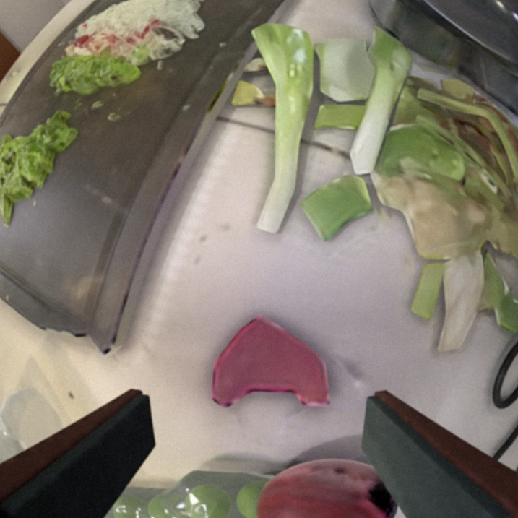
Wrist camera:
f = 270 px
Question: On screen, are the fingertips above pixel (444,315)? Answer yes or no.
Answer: No.

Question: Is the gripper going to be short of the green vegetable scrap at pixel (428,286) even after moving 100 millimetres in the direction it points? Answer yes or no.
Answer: No

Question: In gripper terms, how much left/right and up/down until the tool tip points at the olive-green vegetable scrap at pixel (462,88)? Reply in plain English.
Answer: That's 139 millimetres to the right and 176 millimetres up.

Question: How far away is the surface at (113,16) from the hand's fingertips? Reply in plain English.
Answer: I estimate 264 millimetres.

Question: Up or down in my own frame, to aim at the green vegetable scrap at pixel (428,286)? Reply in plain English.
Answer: Head up to aim at the green vegetable scrap at pixel (428,286).

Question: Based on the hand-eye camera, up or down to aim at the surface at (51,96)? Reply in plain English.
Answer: Looks like up.

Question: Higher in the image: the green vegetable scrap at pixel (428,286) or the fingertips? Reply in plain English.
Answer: In the image, the green vegetable scrap at pixel (428,286) appears higher than the fingertips.

